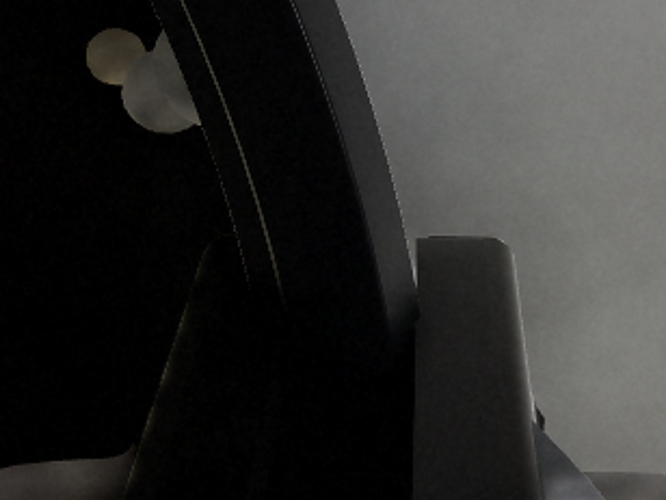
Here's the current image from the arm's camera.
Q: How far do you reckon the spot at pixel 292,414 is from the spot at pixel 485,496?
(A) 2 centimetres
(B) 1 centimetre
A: A
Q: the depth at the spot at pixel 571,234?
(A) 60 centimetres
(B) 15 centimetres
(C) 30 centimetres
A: B
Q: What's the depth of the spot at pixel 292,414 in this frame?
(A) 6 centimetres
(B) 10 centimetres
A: B
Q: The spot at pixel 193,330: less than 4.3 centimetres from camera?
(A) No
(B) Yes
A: A
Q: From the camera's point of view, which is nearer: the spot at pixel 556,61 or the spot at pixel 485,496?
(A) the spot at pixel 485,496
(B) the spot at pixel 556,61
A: A
